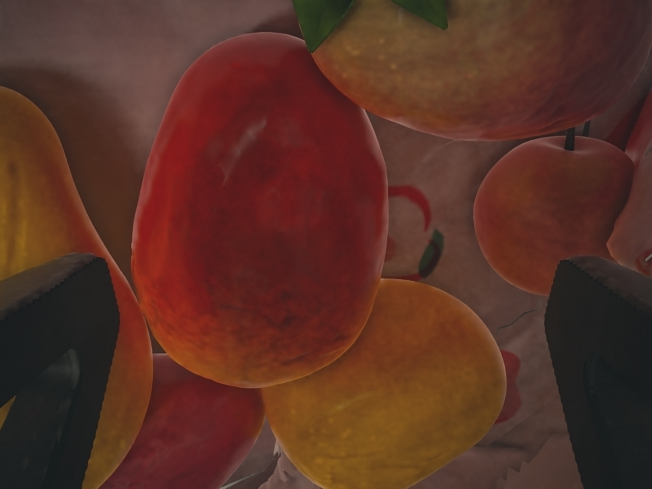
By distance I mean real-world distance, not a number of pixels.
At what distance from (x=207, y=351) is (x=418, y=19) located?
7.3 centimetres

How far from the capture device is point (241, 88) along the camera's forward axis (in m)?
0.10

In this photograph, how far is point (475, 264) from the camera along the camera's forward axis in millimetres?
185

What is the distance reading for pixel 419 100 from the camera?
0.09 metres

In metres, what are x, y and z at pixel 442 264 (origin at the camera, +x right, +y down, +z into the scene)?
(0.034, 0.006, 0.183)

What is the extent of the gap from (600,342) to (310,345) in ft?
0.21

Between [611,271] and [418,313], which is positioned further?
[418,313]

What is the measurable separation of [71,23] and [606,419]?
10.7 centimetres

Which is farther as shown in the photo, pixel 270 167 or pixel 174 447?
pixel 174 447

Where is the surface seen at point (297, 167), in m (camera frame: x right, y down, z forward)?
(-0.005, -0.012, 0.100)

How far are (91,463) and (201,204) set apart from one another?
2.05 inches

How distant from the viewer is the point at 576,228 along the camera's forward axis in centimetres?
13.6

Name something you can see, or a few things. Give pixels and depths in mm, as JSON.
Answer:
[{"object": "red fake fruit", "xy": [300, 282], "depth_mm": 112}]

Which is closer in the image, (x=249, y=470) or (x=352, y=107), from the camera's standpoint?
(x=352, y=107)

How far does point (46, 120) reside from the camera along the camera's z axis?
0.358 feet

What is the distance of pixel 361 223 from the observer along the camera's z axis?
112 mm

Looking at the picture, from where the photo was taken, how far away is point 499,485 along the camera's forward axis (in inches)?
8.62

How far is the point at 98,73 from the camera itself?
0.12 meters
